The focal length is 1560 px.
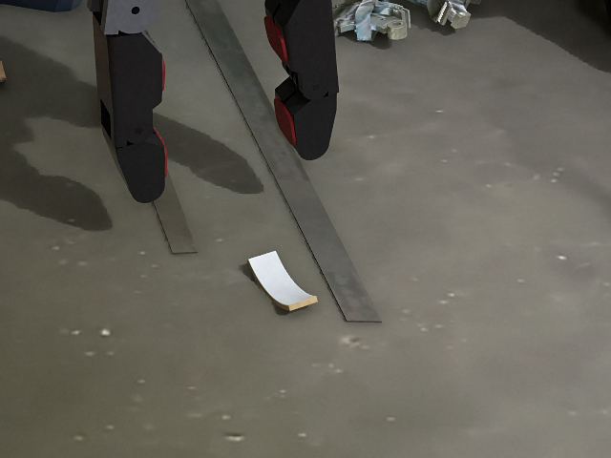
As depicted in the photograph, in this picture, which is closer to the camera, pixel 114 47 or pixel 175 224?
pixel 114 47

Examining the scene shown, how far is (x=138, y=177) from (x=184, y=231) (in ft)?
0.26

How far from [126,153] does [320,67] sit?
151 millimetres

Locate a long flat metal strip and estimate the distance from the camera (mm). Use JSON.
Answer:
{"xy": [364, 308], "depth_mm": 1116}

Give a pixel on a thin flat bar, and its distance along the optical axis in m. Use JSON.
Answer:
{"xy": [183, 238], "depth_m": 1.171}

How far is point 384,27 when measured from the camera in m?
1.40

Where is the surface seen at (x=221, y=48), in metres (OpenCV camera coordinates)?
(-0.075, -0.162, 1.399)

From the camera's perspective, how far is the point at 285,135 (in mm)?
1165

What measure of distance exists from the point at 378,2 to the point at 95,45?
42.1 cm

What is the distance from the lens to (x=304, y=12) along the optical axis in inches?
42.72

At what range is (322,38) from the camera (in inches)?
43.46

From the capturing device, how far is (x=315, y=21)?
1093 mm

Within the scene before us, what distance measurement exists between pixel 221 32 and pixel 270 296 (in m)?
0.38

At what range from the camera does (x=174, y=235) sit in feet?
3.85

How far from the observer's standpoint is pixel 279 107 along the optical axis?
3.793 ft

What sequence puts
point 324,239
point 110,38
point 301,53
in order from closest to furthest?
point 110,38 → point 301,53 → point 324,239

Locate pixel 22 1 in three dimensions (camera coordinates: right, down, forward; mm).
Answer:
(-260, -209, 1437)

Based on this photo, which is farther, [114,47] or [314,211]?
[314,211]

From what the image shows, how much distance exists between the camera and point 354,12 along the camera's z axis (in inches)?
56.51
